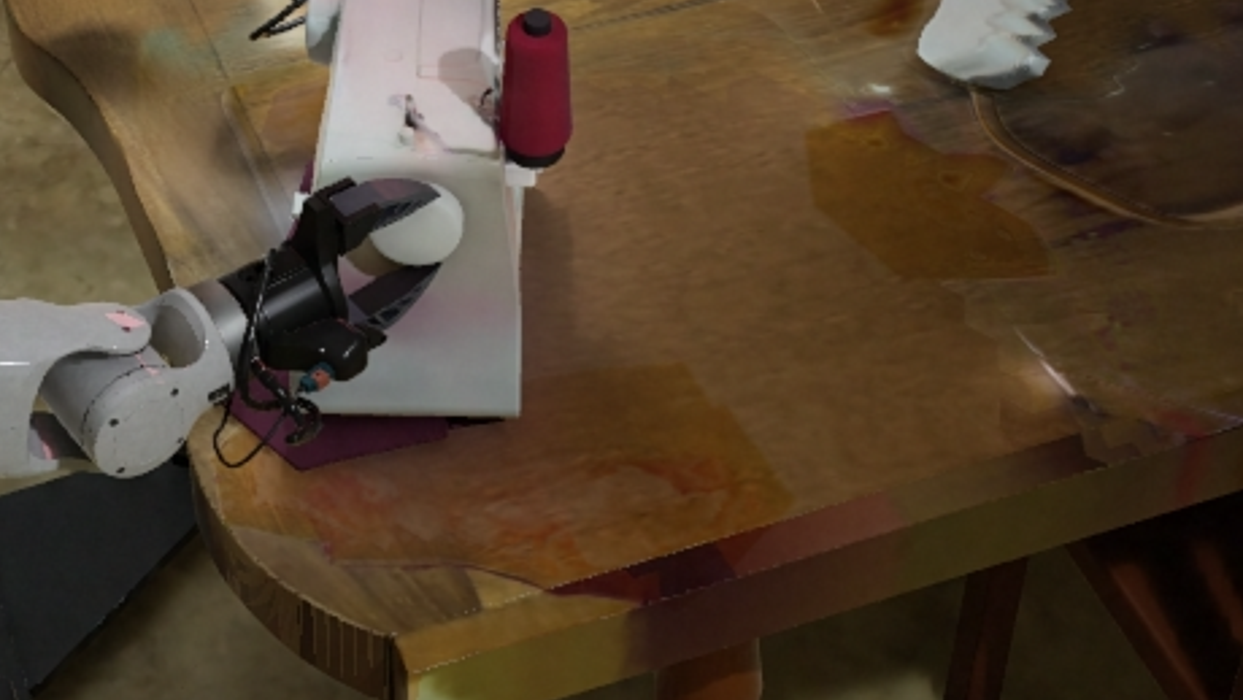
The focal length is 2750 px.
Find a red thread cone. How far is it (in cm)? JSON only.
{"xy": [536, 120], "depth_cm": 187.9}
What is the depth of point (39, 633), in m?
2.91
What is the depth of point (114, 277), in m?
3.40
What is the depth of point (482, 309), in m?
1.99
